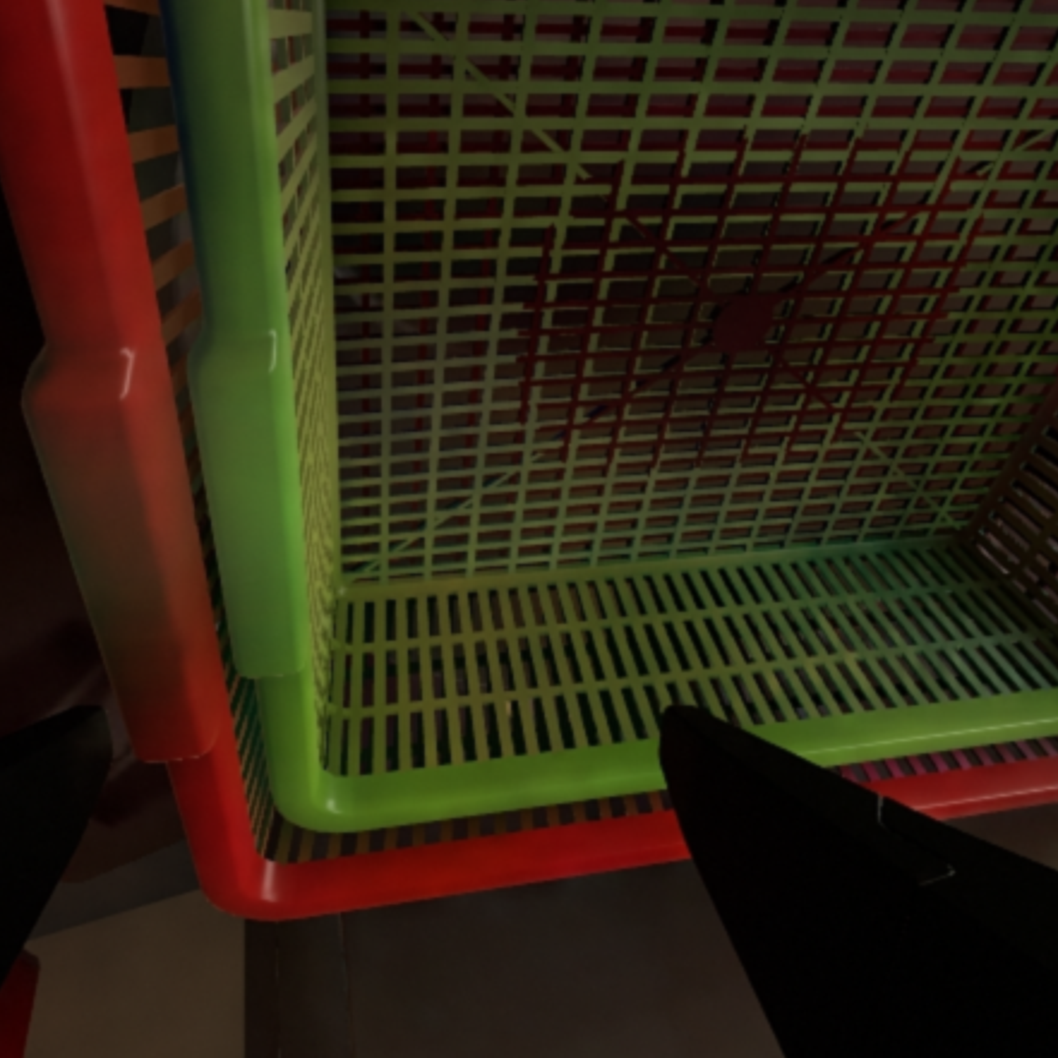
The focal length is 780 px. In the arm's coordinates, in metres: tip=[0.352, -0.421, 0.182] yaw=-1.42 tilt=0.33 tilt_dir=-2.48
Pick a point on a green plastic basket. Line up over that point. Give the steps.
Green plastic basket: pixel (233, 92)
Going straight down, the gripper lands at: (326, 358)
Offset right in the picture ~ -0.012 m
Offset up in the picture ~ 0.081 m
Picture right, in the arm's axes = (cos(yaw), sin(yaw)) = (cos(-1.42), sin(-1.42)) = (0.150, -0.989)
Picture up, in the arm's axes = (-sin(yaw), cos(yaw)) = (0.989, 0.150)
Move = offset right * picture right + offset up * picture up = -0.012 * (0.150, -0.989) + 0.081 * (0.989, 0.150) = (0.078, 0.024) m
Target = tip + move = (0.352, -0.421) + (0.078, 0.024) = (0.430, -0.397) m
Distance to move = sqrt(0.078**2 + 0.024**2) = 0.082 m
Lined up already (within 0.02 m)? 0.082 >= 0.02, so no
